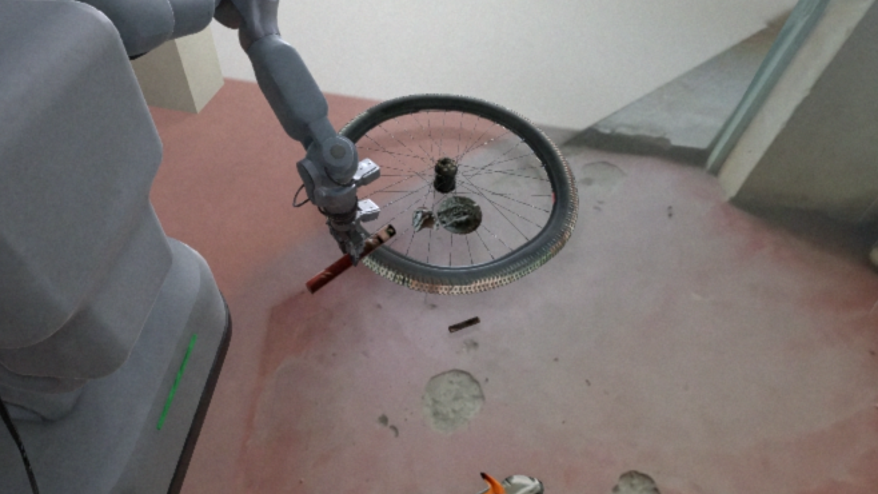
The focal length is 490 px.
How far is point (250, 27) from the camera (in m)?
0.854
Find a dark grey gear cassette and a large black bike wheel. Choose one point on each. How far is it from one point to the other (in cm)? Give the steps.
Dark grey gear cassette: pixel (461, 212), depth ≈ 124.7 cm
Large black bike wheel: pixel (449, 279), depth ≈ 114.5 cm
Difference across the image ≈ 15.9 cm
Depth difference = 124.7 - 114.5 = 10.2 cm
Straight-line distance = √(difference across the image² + depth difference²) = √(15.9² + 10.2²) = 18.9 cm
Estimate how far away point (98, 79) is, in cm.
47.5
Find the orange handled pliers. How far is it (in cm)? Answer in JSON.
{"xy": [513, 485], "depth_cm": 86.9}
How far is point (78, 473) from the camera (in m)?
0.661
